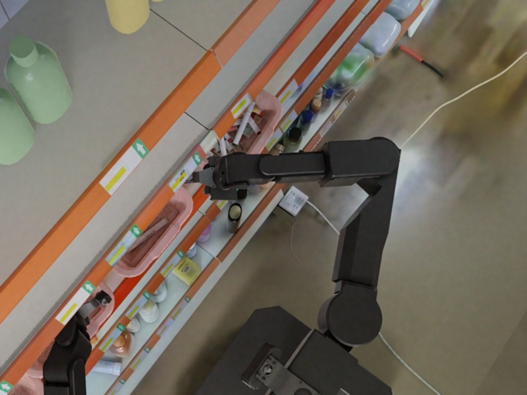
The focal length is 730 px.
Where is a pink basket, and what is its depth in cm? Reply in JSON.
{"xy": [185, 210], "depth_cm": 180.9}
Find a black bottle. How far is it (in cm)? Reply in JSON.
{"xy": [235, 208], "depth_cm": 262.9}
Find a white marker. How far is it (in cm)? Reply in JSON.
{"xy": [244, 121], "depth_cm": 190.3}
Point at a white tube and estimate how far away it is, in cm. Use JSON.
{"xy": [108, 366], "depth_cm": 259.9}
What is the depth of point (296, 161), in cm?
160.0
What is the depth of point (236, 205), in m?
2.635
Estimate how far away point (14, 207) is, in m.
1.122
